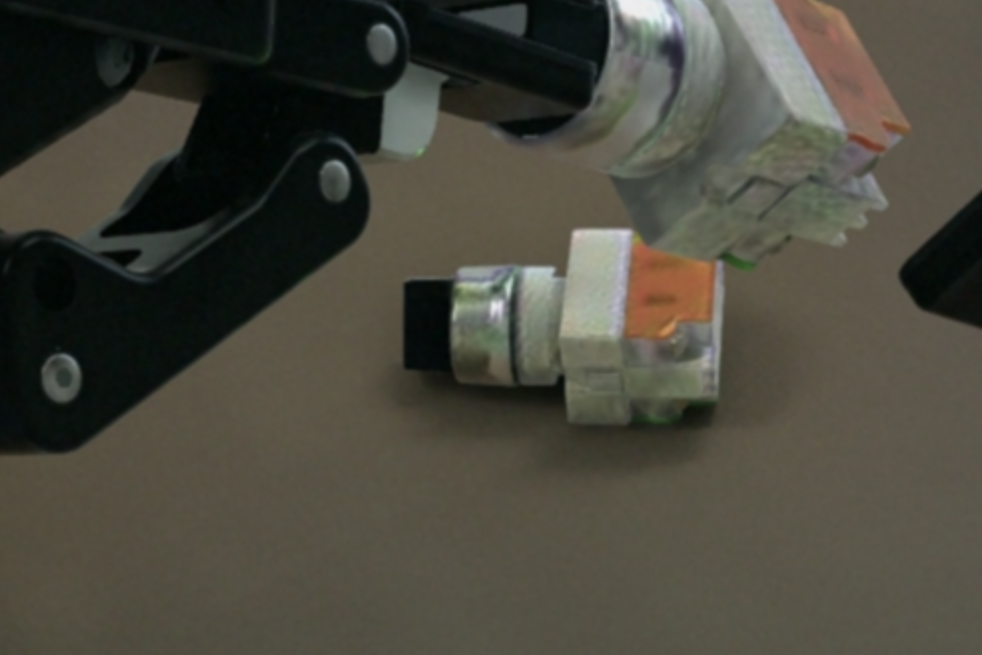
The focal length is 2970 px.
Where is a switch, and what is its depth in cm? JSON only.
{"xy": [663, 334], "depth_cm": 67.7}
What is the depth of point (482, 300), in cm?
69.3
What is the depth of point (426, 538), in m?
0.677
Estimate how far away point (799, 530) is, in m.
0.674
